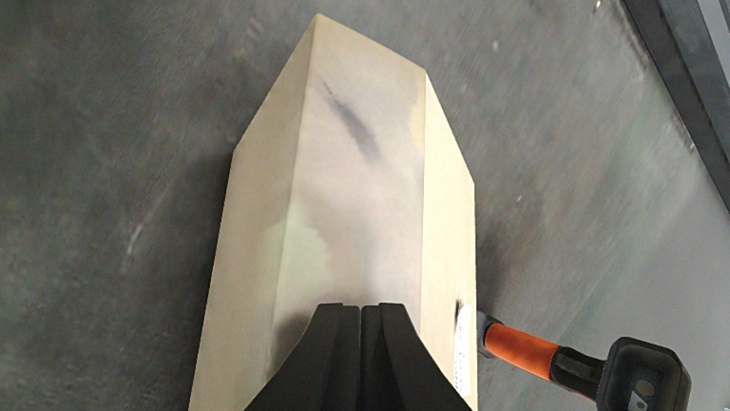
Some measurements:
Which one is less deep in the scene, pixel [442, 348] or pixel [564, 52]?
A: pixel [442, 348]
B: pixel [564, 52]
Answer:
A
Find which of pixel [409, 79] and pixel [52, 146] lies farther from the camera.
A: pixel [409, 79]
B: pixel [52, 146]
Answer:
B
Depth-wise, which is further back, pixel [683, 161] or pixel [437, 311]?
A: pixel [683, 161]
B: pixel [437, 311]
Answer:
A
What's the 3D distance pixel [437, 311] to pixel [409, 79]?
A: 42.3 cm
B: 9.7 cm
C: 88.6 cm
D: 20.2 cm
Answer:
B
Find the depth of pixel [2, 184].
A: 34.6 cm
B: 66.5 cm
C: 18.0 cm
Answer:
C
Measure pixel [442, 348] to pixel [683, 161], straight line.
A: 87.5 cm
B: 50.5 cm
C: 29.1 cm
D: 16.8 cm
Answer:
A
